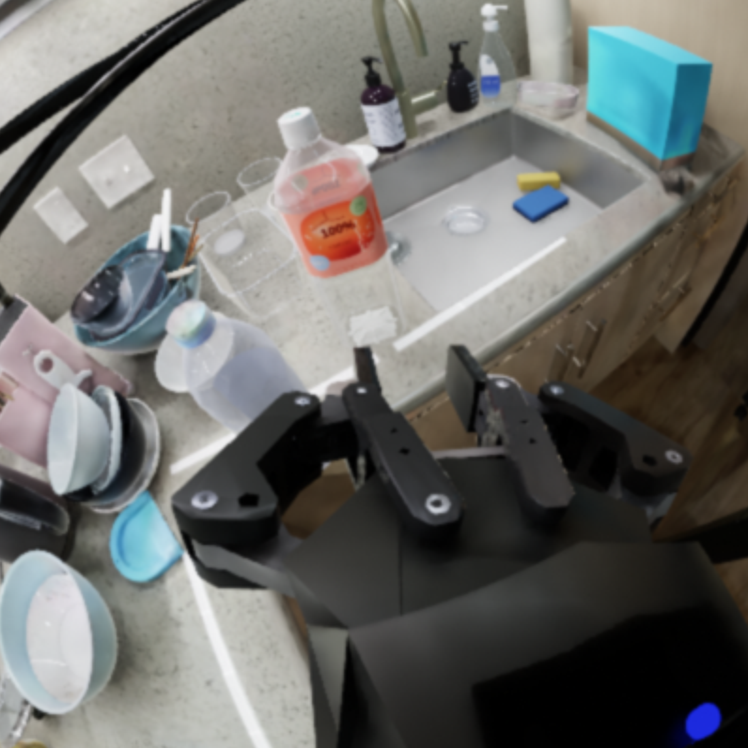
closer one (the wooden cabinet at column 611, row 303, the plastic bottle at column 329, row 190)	the plastic bottle
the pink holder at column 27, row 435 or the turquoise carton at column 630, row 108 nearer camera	the pink holder
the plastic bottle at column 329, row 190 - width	3.4 in
